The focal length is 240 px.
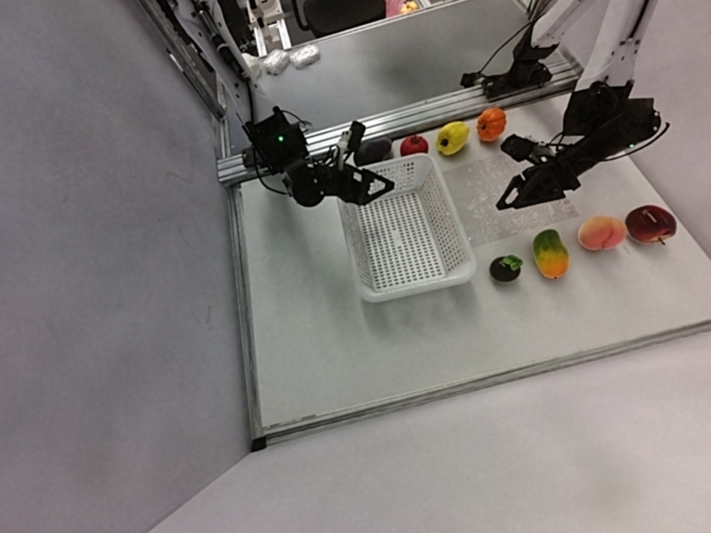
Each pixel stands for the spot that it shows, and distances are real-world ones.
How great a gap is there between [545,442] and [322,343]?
1.445ft

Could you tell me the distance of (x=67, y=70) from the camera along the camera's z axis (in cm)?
37.8

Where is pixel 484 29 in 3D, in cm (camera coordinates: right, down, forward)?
(46.7, -85.6, 87.3)

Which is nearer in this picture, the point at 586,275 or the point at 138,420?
the point at 138,420

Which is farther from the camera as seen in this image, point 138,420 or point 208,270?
point 208,270

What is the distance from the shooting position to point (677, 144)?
57.6 centimetres

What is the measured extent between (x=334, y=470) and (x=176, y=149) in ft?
2.467

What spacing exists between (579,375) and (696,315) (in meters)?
0.337

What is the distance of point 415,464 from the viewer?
29.9cm

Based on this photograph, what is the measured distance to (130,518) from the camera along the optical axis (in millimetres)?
298

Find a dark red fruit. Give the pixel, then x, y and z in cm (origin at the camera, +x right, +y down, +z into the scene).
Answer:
(643, 224), at (65.5, -9.7, 55.3)

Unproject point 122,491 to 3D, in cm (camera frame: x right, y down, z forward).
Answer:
(-28.3, 27.3, 29.7)

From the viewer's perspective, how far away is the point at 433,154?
2.432 ft

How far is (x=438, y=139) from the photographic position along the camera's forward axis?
71.3cm

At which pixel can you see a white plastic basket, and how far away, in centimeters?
(423, 165), 63.5 centimeters

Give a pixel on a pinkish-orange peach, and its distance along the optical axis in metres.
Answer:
(598, 230), 0.547 metres

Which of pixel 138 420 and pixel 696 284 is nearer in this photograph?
pixel 138 420

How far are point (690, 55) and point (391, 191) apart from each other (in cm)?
68.3

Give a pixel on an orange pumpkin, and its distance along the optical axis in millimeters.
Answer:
(494, 126), 670 millimeters

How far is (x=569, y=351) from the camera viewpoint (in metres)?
0.537

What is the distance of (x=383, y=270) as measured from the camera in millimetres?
637

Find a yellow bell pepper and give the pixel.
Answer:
[458, 134]

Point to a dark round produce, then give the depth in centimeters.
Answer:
[507,267], 55.0 centimeters
